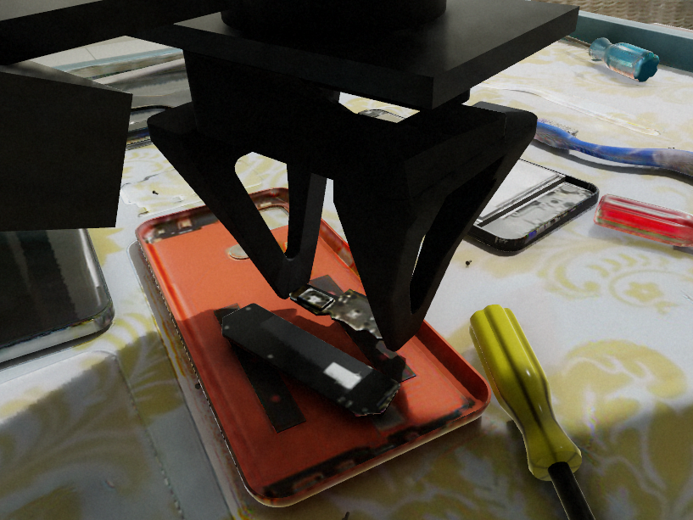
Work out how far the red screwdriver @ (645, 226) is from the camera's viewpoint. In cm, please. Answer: about 25.3 cm
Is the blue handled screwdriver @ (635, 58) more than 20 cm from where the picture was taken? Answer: yep
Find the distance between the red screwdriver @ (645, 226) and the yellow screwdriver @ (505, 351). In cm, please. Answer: about 11.4 cm
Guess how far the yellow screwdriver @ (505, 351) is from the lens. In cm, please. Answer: about 18.1 cm
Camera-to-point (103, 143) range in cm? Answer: about 9.0 cm
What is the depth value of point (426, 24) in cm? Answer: about 13.4 cm
